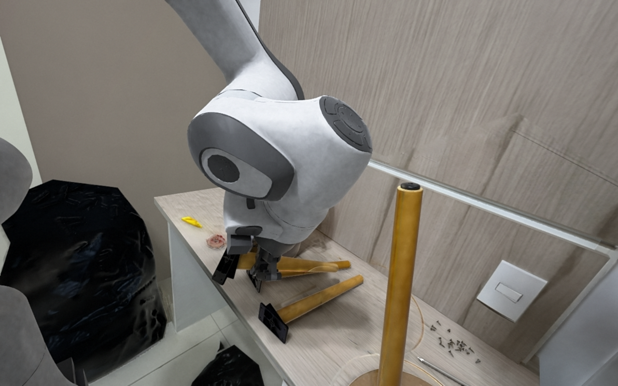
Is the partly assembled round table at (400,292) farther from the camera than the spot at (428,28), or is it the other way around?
The spot at (428,28).
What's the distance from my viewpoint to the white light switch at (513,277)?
About 505 millimeters.
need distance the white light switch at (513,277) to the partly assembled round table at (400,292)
About 410 millimeters.
